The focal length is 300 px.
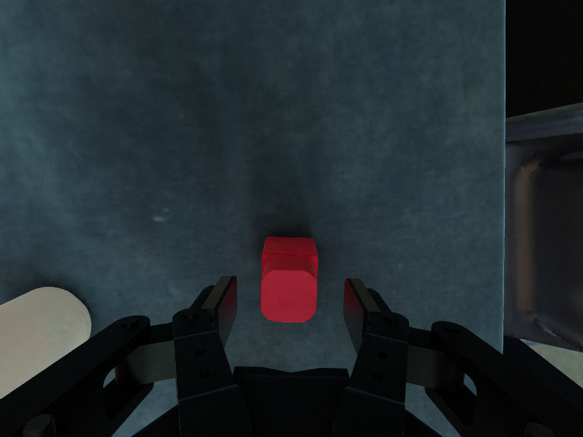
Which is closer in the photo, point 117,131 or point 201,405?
point 201,405

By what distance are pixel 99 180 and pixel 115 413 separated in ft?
0.51

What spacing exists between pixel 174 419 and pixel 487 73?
0.23 metres

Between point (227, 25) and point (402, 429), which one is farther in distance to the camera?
point (227, 25)

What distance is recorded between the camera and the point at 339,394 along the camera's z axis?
0.07m

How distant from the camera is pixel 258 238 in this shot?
205 mm

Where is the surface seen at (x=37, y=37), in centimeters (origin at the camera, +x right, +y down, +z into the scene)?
(-15.3, -10.9, 18.3)

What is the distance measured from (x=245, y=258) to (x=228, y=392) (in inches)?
5.80

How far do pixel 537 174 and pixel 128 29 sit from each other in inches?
15.53

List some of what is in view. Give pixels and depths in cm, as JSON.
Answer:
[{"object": "red block", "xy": [278, 281], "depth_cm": 15.0}]

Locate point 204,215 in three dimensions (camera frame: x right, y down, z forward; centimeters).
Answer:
(-5.8, -0.2, 20.2)

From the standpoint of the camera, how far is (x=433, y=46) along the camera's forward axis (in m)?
0.18

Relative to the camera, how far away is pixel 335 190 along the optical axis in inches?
7.83

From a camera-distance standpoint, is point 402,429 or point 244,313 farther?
point 244,313

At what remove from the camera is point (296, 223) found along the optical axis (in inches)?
7.99

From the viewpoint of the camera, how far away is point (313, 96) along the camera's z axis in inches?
7.41

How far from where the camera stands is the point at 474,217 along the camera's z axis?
0.662 feet

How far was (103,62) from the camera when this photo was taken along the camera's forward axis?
18.5 centimetres
